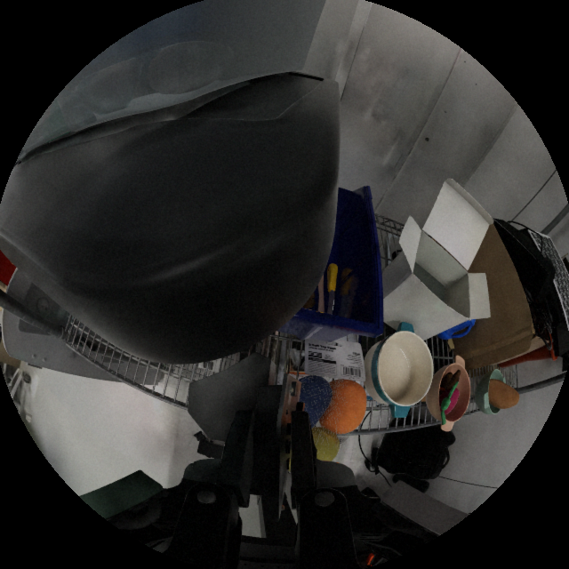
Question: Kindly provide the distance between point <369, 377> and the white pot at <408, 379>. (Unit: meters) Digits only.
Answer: 0.11

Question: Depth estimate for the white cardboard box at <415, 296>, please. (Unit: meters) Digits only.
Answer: 0.26

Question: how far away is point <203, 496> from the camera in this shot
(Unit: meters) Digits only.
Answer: 0.03

